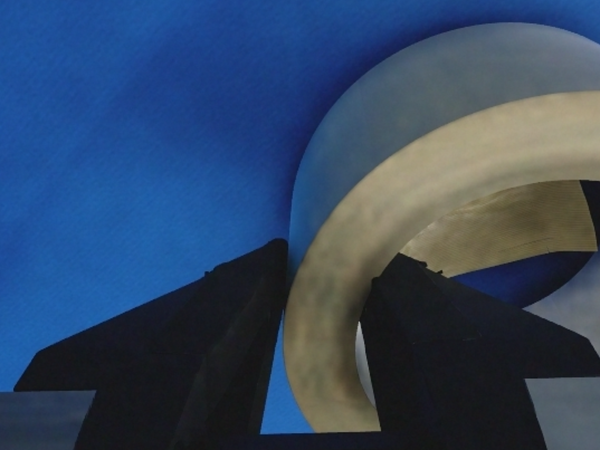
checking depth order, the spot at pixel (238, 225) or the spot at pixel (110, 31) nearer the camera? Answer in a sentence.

Checking the spot at pixel (238, 225) against the spot at pixel (110, 31), the one with less depth is the spot at pixel (110, 31).

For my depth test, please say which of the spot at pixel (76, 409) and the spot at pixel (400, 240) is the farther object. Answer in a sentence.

Between the spot at pixel (76, 409) and the spot at pixel (400, 240), the object deeper in the scene is the spot at pixel (400, 240).

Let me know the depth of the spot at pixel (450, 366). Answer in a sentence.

The camera's distance to the spot at pixel (450, 366) comes out to 3.3 inches.

